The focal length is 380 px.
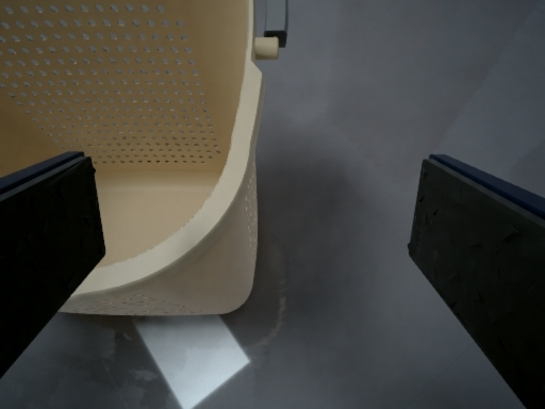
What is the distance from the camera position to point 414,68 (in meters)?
0.565

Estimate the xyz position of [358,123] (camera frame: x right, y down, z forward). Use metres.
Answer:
(0.122, -0.116, 0.533)

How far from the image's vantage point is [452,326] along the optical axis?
42.6 cm

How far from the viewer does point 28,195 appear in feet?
0.206

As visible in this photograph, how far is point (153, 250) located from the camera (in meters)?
0.132

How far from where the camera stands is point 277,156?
51.9 centimetres

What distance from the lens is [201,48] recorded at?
12.03 inches

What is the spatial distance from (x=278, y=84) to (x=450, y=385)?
0.446m

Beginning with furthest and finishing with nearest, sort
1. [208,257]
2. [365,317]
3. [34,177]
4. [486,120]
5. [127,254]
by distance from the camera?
1. [486,120]
2. [127,254]
3. [365,317]
4. [208,257]
5. [34,177]

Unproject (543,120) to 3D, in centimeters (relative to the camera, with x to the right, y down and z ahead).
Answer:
(37.6, -11.6, 52.2)

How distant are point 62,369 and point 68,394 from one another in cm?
2.9

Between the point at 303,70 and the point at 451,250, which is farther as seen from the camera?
the point at 303,70

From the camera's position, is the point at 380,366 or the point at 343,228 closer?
the point at 380,366

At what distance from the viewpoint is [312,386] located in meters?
0.409

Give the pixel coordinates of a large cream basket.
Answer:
(151,239)

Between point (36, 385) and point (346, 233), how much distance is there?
15.62 inches

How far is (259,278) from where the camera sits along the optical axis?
45.6 centimetres

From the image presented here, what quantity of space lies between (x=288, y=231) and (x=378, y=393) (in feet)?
0.675
